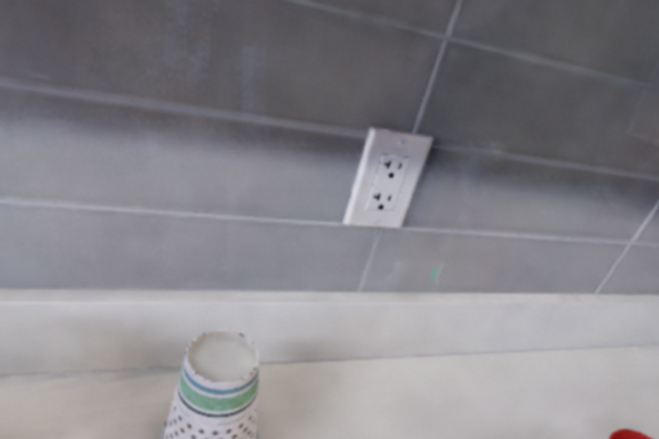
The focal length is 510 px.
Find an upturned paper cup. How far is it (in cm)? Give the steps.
Position in the image: (226, 396)
Edge pixels: (172, 402), (257, 405)
Size in pixels = sqrt((257 - 172)^2 + (405 - 402)^2) = 85 px
True size: about 7.1 cm
Distance from the camera = focal length * true size / size in pixels = 510 * 7.1 / 85 = 42.6 cm
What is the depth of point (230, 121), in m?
0.454
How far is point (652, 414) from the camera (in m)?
0.780
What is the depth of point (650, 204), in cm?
70.5
